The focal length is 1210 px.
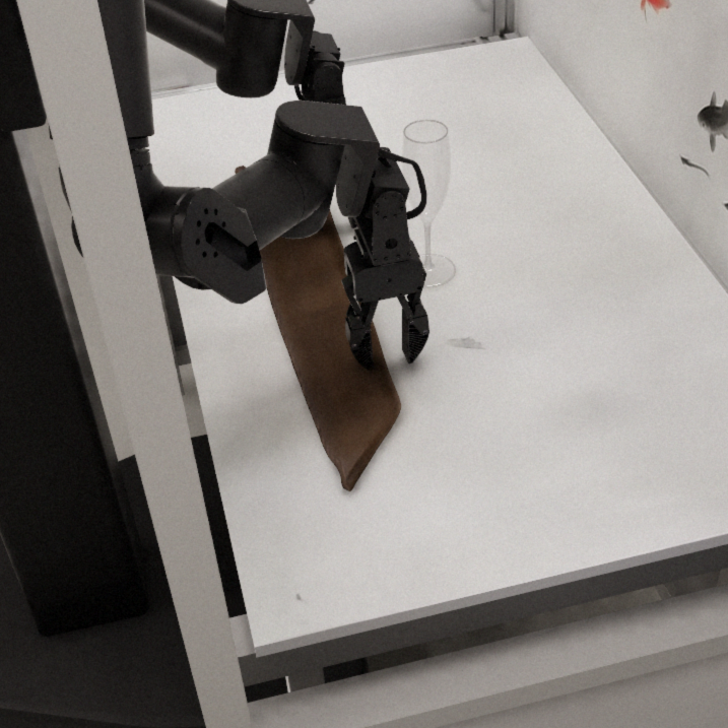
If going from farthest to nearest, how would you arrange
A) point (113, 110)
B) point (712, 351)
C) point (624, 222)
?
1. point (624, 222)
2. point (712, 351)
3. point (113, 110)

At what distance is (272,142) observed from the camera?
4.024 ft

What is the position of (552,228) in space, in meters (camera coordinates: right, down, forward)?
(0.261, -0.187, 1.667)

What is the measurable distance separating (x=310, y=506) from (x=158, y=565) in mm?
624

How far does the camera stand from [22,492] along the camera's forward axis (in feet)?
5.165

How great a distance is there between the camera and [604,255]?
1616mm

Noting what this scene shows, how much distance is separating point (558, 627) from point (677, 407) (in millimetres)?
305

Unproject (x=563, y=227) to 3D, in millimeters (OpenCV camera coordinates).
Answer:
(275, -188, 1668)

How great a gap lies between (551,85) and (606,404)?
0.751m

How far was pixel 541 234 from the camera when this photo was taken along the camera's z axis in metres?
1.660

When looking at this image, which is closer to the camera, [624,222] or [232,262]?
[232,262]

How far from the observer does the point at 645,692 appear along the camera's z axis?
52.29 inches

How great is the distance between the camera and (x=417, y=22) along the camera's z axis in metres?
2.145

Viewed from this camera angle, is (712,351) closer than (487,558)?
No

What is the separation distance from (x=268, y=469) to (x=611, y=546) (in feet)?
1.266

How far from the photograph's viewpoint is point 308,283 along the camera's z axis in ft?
5.213

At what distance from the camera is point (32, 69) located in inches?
47.08

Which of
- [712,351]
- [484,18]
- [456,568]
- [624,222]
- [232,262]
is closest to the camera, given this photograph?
[232,262]

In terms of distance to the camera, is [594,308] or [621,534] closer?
[621,534]

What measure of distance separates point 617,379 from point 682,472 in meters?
0.161

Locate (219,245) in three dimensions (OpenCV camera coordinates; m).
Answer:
(-0.125, -0.103, 1.047)

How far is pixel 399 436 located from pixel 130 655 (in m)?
0.616

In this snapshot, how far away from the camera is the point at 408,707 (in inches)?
47.33
